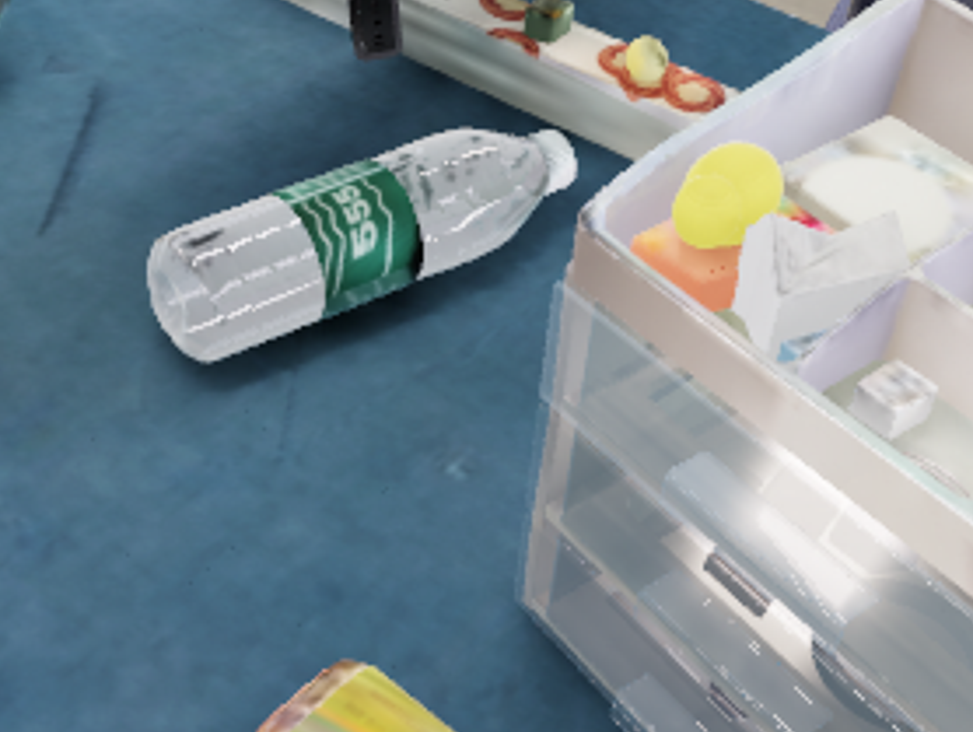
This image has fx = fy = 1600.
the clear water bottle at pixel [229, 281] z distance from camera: 27.1 in
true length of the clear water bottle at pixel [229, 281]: 8.0 in
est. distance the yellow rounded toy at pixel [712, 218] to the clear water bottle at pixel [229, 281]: 10.7 in
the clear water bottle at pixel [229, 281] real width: 2.4 in
